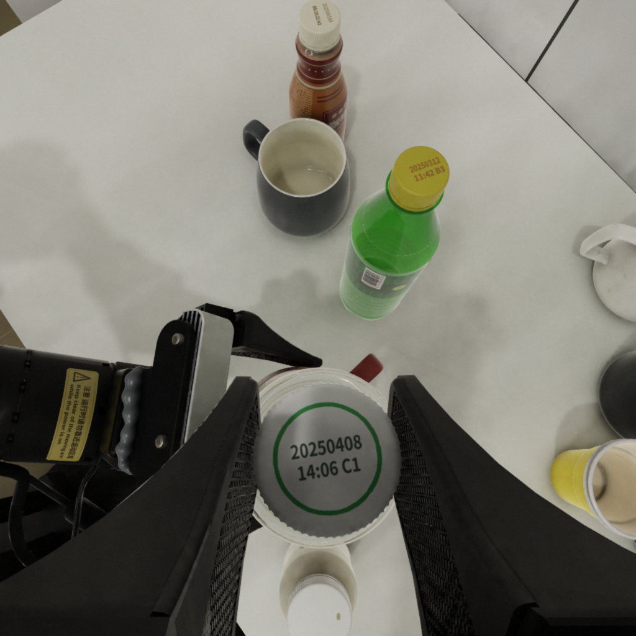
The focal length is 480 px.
**Question:** what is distance of the green soda bottle located at <393, 232> to the camera
**Answer:** 294 mm

**Question:** Looking at this photo, is the brown drink bottle located at <320, 82> or the point at <361, 18> farther from where the picture was taken?
**Answer:** the point at <361, 18>

**Question:** Camera-wise, the point at <400, 206> or the dark gray mug located at <308, 185>, which is closer?
**Answer:** the point at <400, 206>

**Question:** How far is the dark gray mug located at <308, 185> located from the green soda bottle located at <393, 232>?
**Answer:** 242 mm

